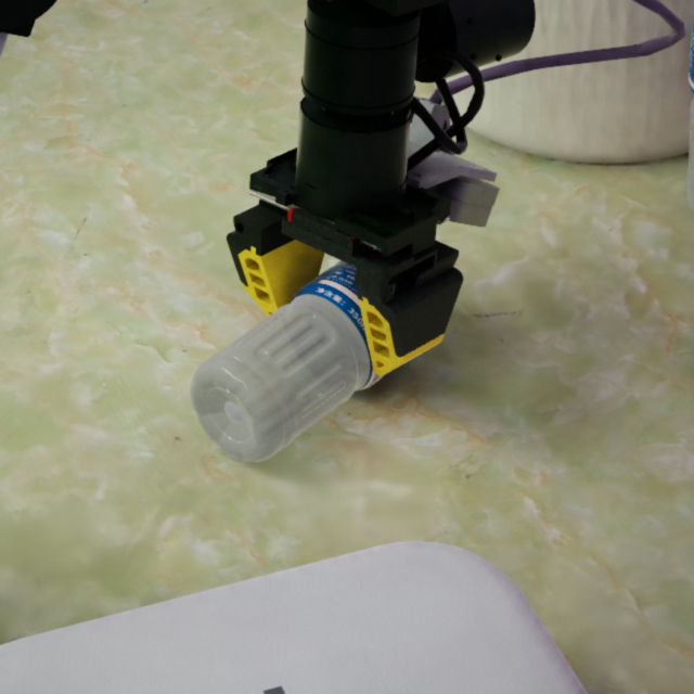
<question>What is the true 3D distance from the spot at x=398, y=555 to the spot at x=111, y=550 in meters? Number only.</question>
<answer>0.20</answer>
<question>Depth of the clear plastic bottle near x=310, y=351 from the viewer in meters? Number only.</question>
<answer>1.33</answer>
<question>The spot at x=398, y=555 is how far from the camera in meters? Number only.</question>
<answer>1.15</answer>
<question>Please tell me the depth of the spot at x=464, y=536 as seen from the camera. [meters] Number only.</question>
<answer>1.29</answer>
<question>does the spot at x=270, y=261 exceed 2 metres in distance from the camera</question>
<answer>no</answer>
